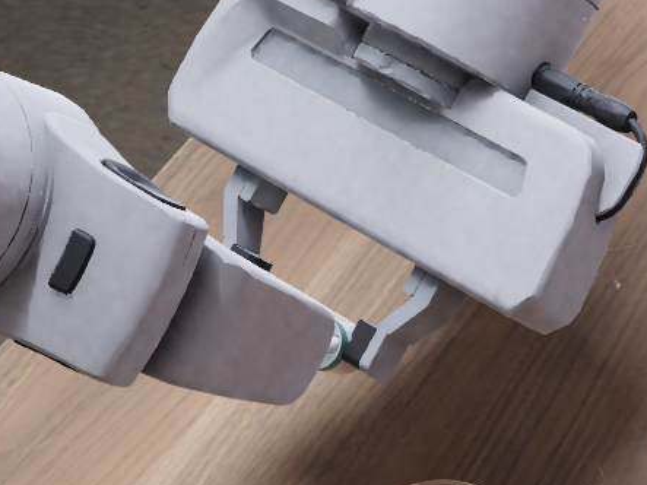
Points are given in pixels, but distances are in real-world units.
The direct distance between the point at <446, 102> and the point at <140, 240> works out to 195 mm.
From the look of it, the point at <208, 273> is 1031 mm from the camera.
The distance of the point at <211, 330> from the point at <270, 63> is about 212 mm.
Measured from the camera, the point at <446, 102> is 1166 mm away.
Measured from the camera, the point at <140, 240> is 1012 mm away.
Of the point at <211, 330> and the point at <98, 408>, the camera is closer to the point at <211, 330>.
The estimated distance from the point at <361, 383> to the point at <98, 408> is 118 mm.
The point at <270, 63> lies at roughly 1219 mm from the camera.
